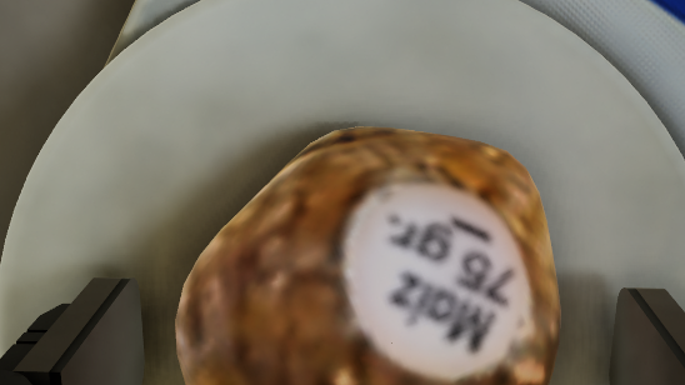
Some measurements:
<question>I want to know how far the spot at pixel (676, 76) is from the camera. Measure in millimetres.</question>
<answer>About 166 mm.</answer>
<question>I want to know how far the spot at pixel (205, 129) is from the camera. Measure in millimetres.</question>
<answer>About 155 mm.</answer>
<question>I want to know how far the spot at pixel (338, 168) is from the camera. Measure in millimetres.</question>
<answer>About 127 mm.</answer>
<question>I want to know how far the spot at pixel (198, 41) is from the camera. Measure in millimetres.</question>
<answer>About 155 mm.</answer>
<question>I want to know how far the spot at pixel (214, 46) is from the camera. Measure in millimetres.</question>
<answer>About 155 mm.</answer>
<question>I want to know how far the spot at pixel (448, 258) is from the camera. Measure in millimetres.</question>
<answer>About 117 mm.</answer>
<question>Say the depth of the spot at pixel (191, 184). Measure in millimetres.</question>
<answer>About 156 mm.</answer>
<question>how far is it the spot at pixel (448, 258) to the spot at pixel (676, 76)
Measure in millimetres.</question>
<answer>About 79 mm.</answer>
